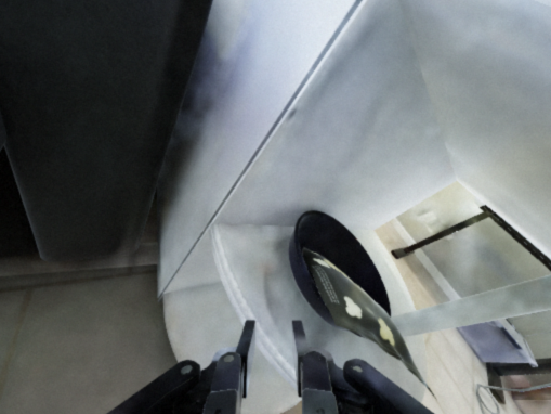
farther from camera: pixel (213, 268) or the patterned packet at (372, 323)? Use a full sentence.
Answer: Of pixel (213, 268) and the patterned packet at (372, 323), the one farther from the camera is pixel (213, 268).
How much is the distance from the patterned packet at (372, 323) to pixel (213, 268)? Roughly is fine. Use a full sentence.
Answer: Between the patterned packet at (372, 323) and pixel (213, 268), the distance is 12 inches.
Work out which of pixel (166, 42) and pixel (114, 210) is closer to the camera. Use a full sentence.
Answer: Comparing pixel (166, 42) and pixel (114, 210), the smaller distance from the camera belongs to pixel (166, 42).
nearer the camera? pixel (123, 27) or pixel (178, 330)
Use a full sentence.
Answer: In the depth comparison of pixel (123, 27) and pixel (178, 330), the closer one is pixel (123, 27).
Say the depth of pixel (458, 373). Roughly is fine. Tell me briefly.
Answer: The camera's distance to pixel (458, 373) comes out to 40 inches.
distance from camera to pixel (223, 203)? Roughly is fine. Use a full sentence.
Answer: From the viewpoint of this photo, pixel (223, 203) is 9 inches away.
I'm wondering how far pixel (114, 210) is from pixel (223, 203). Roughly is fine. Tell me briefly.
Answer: Straight-line distance, pixel (223, 203) to pixel (114, 210): 9 inches.
